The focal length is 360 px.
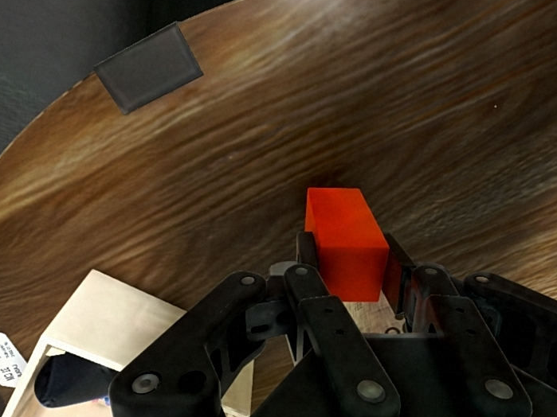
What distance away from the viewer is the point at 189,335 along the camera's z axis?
0.09m

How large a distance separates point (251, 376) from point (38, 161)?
19.4 cm

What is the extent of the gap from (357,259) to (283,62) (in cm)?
11.2

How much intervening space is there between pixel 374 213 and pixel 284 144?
7.5 cm

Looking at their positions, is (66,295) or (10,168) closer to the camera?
(10,168)

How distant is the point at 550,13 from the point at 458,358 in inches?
7.64

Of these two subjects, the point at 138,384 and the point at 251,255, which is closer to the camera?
the point at 138,384

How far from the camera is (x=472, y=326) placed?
3.50 inches

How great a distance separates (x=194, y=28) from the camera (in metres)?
0.18

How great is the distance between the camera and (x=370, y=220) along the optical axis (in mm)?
164

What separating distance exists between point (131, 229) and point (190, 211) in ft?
0.14

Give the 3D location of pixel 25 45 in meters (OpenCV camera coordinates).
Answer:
(-0.540, -0.348, 0.781)

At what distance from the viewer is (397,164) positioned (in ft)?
0.71

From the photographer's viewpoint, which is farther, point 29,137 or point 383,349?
point 29,137

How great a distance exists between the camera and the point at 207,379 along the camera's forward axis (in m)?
0.08

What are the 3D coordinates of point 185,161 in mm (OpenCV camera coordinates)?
(-55, -28, 216)

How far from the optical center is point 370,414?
66 mm

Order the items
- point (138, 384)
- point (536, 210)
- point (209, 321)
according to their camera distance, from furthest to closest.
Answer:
point (536, 210)
point (209, 321)
point (138, 384)

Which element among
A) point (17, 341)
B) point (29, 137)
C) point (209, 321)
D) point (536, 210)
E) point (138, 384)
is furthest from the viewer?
point (17, 341)

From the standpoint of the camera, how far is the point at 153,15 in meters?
1.08

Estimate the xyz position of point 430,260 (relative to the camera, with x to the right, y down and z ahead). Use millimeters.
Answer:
(106, 36, 249)

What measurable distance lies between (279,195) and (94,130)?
11.3 cm

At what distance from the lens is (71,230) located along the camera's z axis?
237 millimetres
